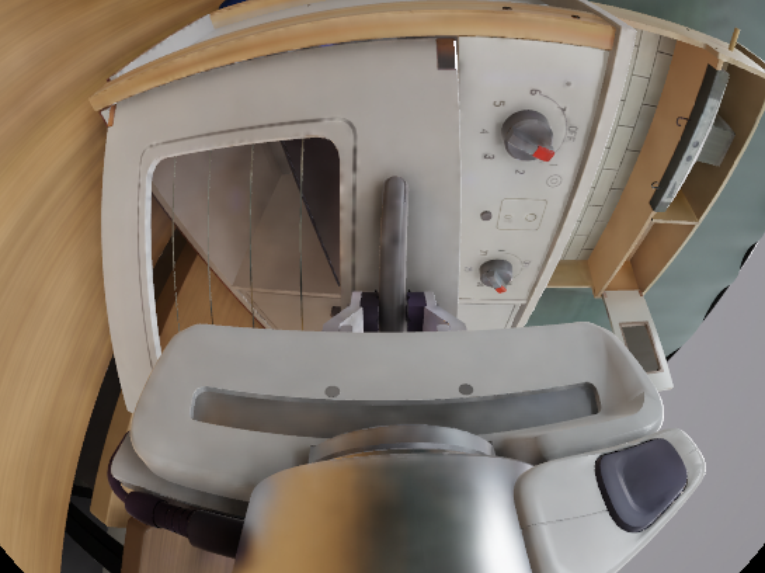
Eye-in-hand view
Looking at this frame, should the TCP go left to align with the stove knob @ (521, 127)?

No.

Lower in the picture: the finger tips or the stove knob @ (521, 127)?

The finger tips.

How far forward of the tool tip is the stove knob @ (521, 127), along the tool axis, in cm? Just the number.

7

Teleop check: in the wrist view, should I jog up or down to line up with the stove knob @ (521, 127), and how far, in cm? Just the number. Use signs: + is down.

-9

